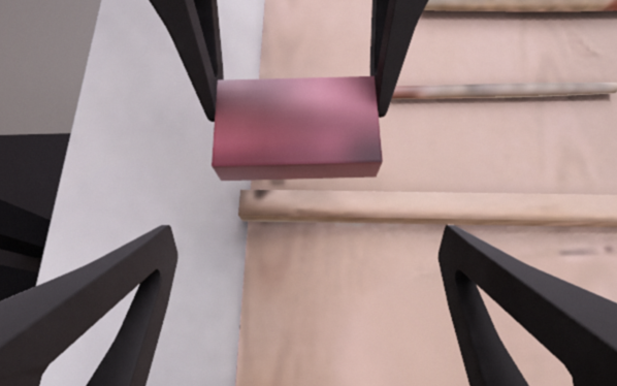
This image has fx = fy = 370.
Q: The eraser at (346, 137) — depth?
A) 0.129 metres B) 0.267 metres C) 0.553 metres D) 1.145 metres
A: A) 0.129 metres
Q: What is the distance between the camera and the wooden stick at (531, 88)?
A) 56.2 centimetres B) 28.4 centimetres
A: B) 28.4 centimetres
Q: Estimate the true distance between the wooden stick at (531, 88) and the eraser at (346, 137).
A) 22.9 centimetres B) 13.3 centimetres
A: A) 22.9 centimetres
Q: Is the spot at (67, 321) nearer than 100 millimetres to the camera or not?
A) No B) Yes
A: B) Yes
